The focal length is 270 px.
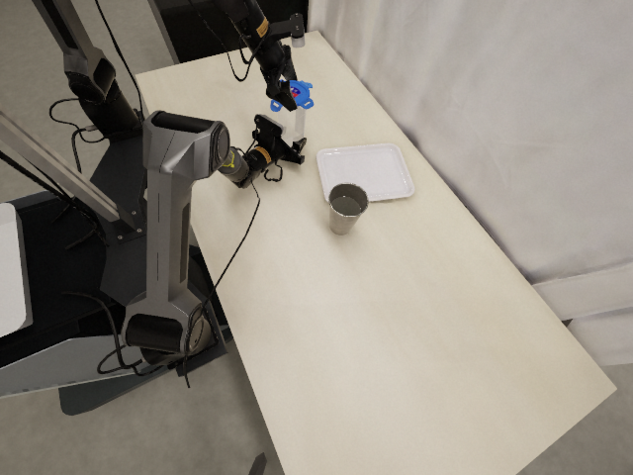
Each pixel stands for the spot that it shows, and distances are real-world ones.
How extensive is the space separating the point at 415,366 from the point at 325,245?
13.04 inches

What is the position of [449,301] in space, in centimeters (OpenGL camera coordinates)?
(31.4, -15.1, -62.7)

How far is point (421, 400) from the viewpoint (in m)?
0.54

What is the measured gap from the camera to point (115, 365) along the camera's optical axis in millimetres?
837

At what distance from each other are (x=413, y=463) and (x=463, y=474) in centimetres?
9.3

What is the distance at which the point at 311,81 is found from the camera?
3.003ft

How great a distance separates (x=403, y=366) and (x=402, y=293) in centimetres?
15.7

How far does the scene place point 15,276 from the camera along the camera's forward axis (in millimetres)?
562

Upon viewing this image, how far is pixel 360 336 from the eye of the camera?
1.908 ft

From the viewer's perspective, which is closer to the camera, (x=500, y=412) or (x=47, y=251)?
(x=500, y=412)

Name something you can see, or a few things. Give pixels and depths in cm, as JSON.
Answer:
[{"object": "blue lid", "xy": [302, 99], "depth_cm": 62.2}, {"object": "silver metal cup", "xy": [352, 199], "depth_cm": 63.2}]

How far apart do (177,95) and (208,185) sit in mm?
373

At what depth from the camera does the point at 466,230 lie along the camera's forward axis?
0.71m

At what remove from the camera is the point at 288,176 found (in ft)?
2.45

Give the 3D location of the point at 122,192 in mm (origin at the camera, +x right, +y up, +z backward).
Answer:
(-472, 109, -645)

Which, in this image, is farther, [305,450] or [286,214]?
[286,214]

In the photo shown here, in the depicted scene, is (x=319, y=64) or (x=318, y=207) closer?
(x=318, y=207)

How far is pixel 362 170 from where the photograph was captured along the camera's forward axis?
76.7 centimetres
